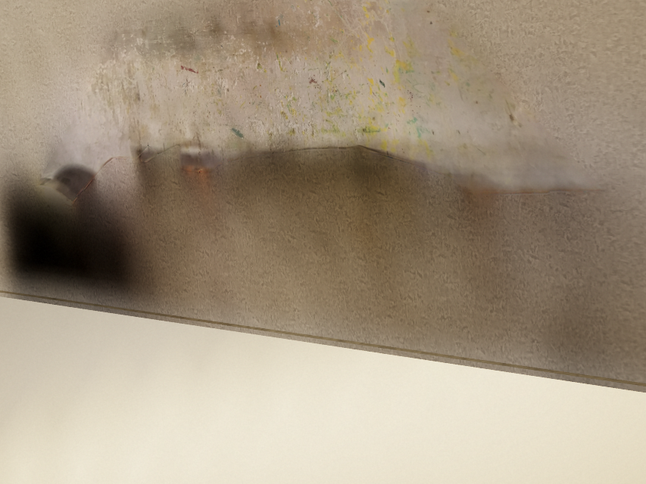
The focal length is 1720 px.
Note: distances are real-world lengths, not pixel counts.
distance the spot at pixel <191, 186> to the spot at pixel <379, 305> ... 0.7 m
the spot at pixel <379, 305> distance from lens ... 4.0 m
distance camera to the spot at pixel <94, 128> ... 4.7 m
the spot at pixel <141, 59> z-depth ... 4.5 m
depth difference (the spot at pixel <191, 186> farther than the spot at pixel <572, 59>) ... 1.0 m
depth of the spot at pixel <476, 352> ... 3.8 m
